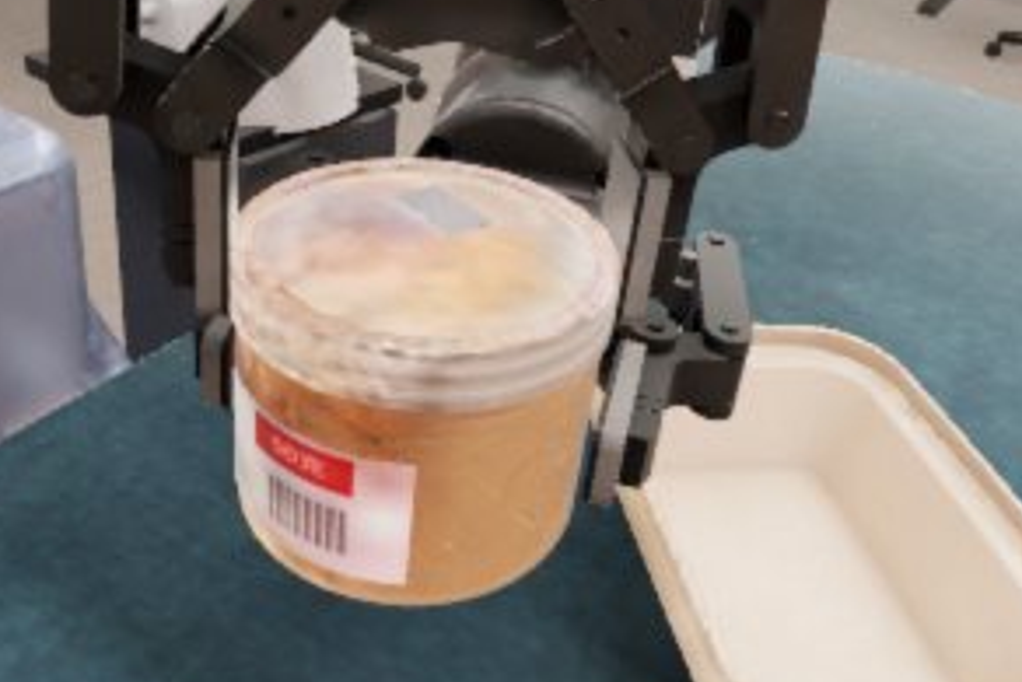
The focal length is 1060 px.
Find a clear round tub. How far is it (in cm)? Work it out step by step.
Position in the image: (407, 543)
Edges: (234, 461), (576, 487)
Size in the image = √((576 − 234)² + (487 − 461)²) = 343 px
Actual size ≈ 7.4 cm
Distance = focal length × actual size / size in the image = 1060 × 7.4 / 343 = 22.9 cm
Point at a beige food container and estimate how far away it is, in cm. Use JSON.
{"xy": [841, 606], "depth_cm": 37.5}
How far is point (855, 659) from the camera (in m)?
0.355
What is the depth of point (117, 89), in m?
0.190
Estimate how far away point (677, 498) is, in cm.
41.6
